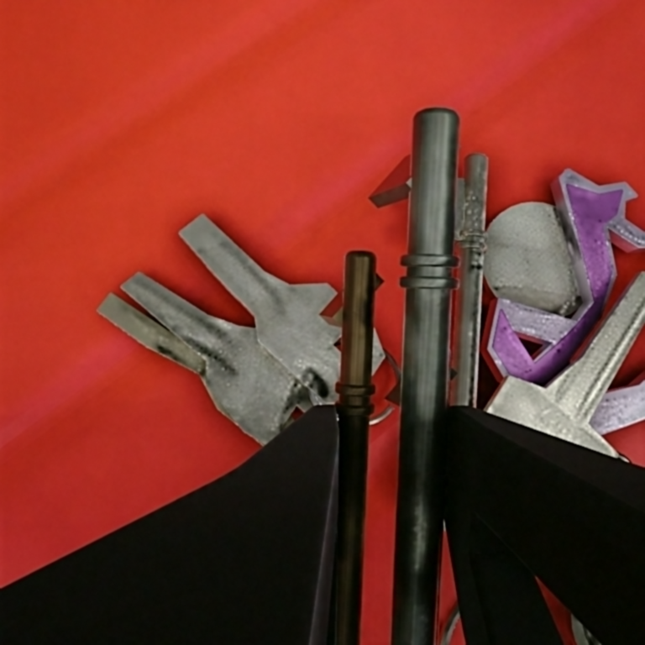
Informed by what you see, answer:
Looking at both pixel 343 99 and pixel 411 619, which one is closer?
pixel 411 619

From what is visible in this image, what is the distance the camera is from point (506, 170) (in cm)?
12.9

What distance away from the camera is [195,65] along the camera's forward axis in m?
0.128

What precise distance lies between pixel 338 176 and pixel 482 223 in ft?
0.106

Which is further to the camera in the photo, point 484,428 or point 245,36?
point 245,36

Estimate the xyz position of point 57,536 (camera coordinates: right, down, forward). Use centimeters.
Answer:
(-4.9, 4.0, 10.9)

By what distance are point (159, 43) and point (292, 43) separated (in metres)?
0.029

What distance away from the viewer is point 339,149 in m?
0.127

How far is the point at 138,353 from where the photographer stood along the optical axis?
0.382ft

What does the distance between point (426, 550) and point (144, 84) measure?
0.109 meters

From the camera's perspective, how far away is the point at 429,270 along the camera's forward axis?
2.59 inches

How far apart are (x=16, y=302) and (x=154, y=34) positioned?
0.214ft

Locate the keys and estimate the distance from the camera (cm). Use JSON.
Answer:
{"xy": [416, 390], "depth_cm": 6.7}

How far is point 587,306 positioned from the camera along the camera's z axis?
0.119 m

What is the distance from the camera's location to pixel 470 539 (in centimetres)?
6.4

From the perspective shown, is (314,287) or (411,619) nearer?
(411,619)

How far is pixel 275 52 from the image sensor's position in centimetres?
13.0

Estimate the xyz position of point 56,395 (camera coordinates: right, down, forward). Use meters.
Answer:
(-0.052, 0.014, 0.114)
